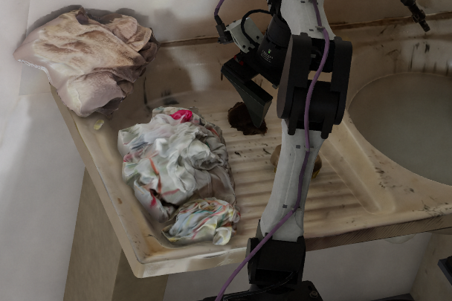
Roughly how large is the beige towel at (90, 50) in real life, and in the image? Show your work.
Actual size ≈ 19.7 cm
Edges: (55, 18), (133, 89)
Size in pixels = √((133 - 55)² + (89 - 18)²) = 105 px
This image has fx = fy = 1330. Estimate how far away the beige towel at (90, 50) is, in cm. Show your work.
Depth = focal length · actual size / size in pixels = 1330 · 19.7 / 105 = 249.5 cm
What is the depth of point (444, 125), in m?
2.721
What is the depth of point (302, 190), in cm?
201.1
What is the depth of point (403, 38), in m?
2.813
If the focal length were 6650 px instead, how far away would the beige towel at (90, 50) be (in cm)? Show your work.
Depth = focal length · actual size / size in pixels = 6650 · 19.7 / 105 = 1247.7 cm
